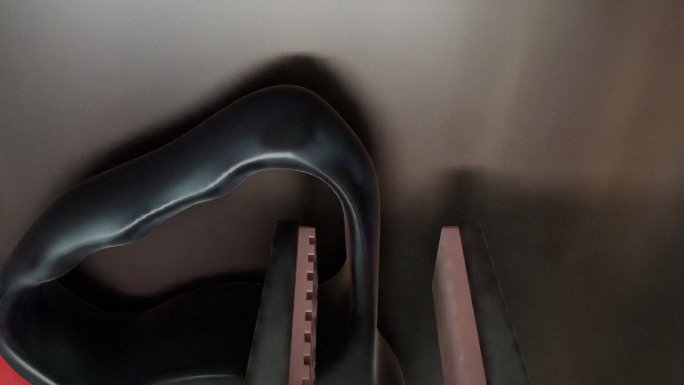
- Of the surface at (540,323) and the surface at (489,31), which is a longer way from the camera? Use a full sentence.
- Comparing the surface at (489,31) and the surface at (540,323), the more distant object is the surface at (540,323).
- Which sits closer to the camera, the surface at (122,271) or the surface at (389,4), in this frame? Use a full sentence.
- The surface at (122,271) and the surface at (389,4) differ in depth, and the closer of them is the surface at (389,4).
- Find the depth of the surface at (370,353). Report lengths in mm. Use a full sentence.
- The surface at (370,353) lies at roughly 118 millimetres from the camera.
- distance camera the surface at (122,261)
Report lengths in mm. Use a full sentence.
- In this image, the depth of the surface at (122,261) is roughly 141 millimetres.
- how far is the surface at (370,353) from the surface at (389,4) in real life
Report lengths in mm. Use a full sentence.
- The straight-line distance between the surface at (389,4) and the surface at (370,353) is 67 millimetres.
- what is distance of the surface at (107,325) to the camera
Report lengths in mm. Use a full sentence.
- Seen from the camera, the surface at (107,325) lies at a depth of 139 millimetres.
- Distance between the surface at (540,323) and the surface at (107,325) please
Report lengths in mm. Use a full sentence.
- In the real scene, the surface at (540,323) and the surface at (107,325) are separated by 106 millimetres, point to point.
